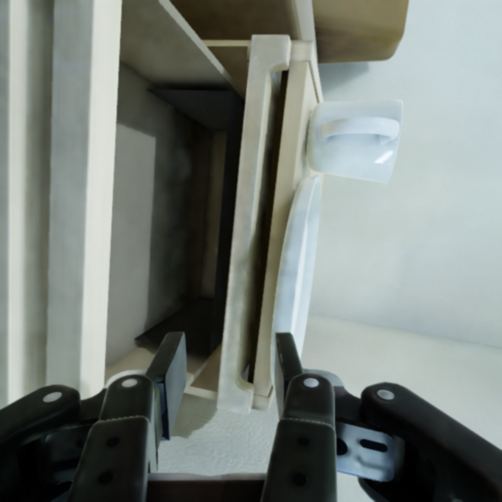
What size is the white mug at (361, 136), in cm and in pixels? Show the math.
Actual size: about 9.9 cm
Opposite edges: (306, 129), (399, 142)
Apparent size = sqrt((399 - 306)^2 + (142 - 129)^2) = 94 px
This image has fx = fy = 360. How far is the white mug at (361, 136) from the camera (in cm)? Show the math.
Distance from the camera = focal length * actual size / apparent size = 360 * 9.9 / 94 = 37.9 cm
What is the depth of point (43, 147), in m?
0.178
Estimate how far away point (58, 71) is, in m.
0.159
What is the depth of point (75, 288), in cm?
17.0
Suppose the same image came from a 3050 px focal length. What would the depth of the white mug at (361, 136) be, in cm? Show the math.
Distance from the camera = focal length * actual size / apparent size = 3050 * 9.9 / 94 = 321.2 cm
